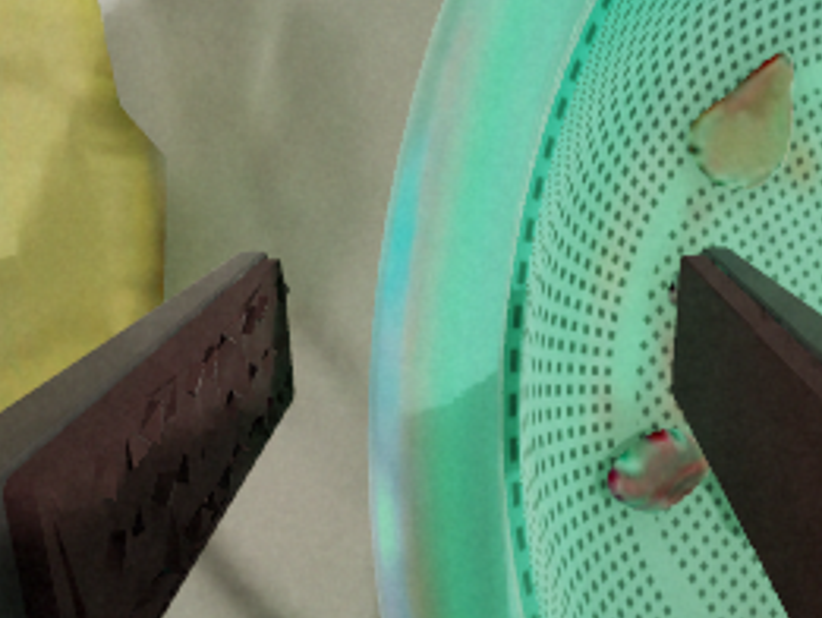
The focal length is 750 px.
For this image, determine the depth of the spot at (590, 392). No need to be exact. Write numbers in words.
seventeen centimetres
which direction should the robot hand go, and how much, to face the spot at (590, 392) straight on
No need to be exact. Write numbers in words.
two centimetres right, then four centimetres down
How far is it, along the gripper's heading, from the fingertips to the spot at (650, 301)? No need to be exact. Write numbers in words.
eight centimetres
Identify whether the spot at (650, 301) is left or right of the gripper in the image.
right
